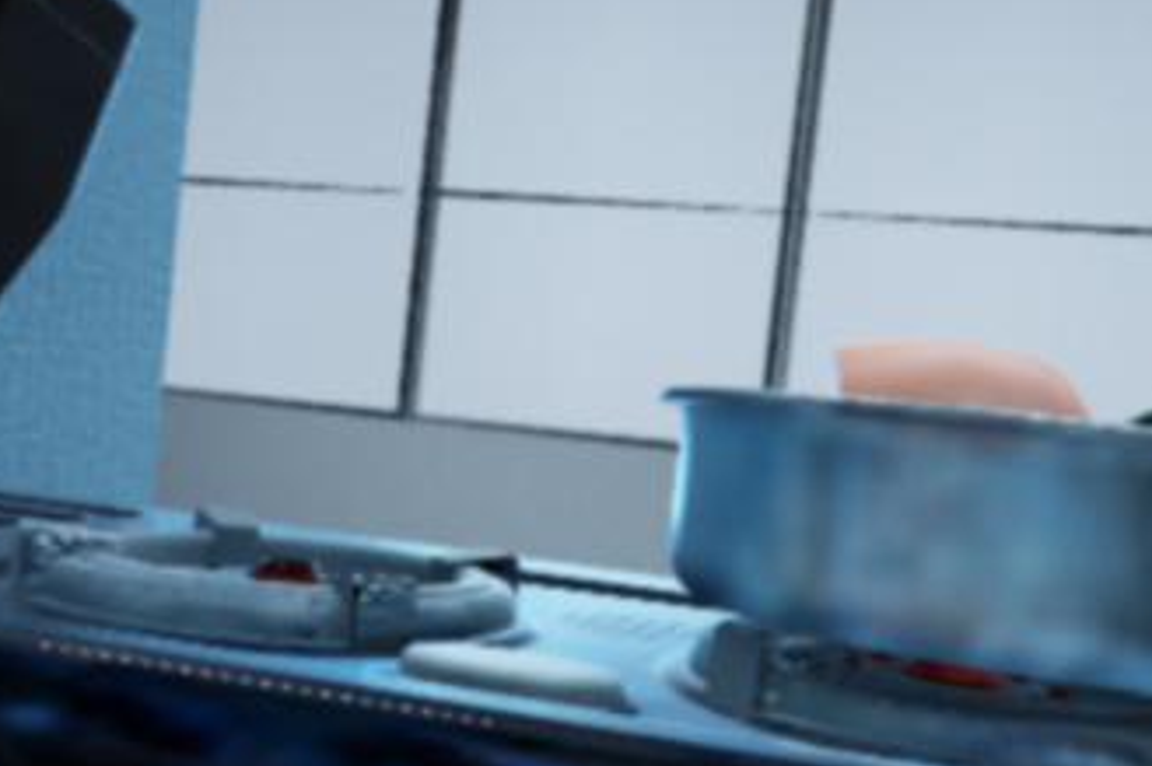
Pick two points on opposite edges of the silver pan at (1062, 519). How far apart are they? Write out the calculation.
Real size ≈ 3.0 cm
Edges: (998, 670), (1030, 413)
Size in pixels = √((1030 − 998)² + (670 − 413)²) = 259 px
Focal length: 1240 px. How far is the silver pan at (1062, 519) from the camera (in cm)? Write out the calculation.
Distance from the camera = focal length × real size / size in pixels = 1240 × 3.0 / 259 = 14.4 cm
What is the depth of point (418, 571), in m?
0.24
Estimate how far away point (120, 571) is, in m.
0.18
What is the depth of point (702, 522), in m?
0.17
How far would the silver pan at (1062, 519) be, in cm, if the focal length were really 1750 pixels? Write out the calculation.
Distance from the camera = focal length × real size / size in pixels = 1750 × 3.0 / 259 = 20.3 cm
